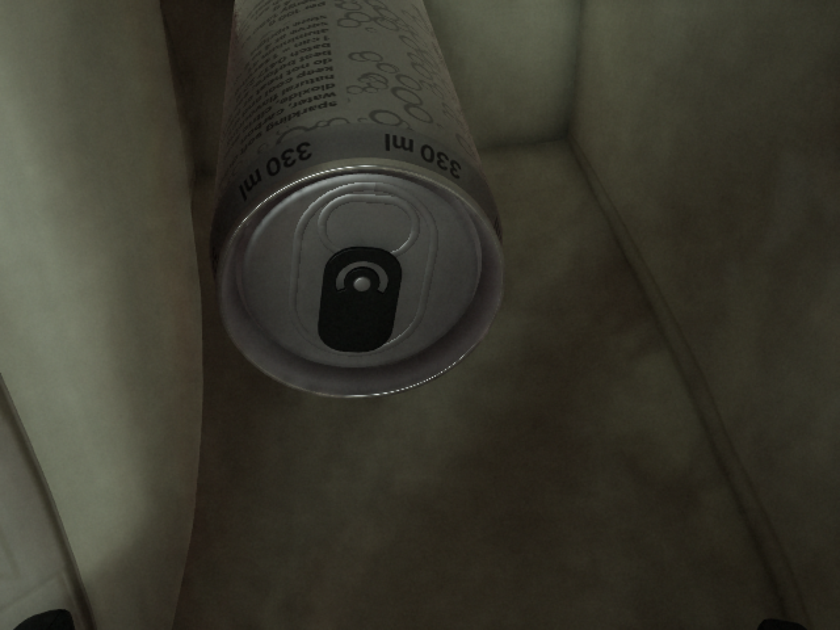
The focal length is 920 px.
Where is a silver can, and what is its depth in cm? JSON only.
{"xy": [324, 164], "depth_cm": 15.3}
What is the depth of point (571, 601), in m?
0.190
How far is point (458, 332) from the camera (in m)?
0.183
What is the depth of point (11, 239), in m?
0.098
